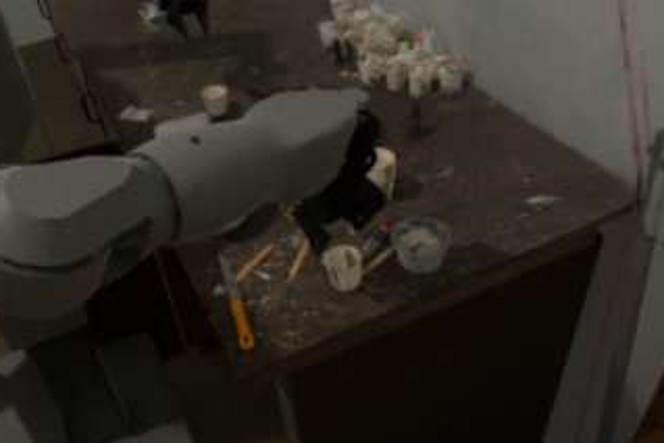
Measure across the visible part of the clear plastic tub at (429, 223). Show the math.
True size ≈ 9.0 cm
Edges: (393, 244), (451, 244)
Size in pixels = 451 - 393 = 58 px
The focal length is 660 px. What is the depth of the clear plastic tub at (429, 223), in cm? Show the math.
Depth = focal length × true size / size in pixels = 660 × 9.0 / 58 = 102.4 cm
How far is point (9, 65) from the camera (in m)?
0.94
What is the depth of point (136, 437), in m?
1.58
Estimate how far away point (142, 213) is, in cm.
55.1
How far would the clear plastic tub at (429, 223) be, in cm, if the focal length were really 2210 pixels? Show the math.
Depth = focal length × true size / size in pixels = 2210 × 9.0 / 58 = 342.9 cm
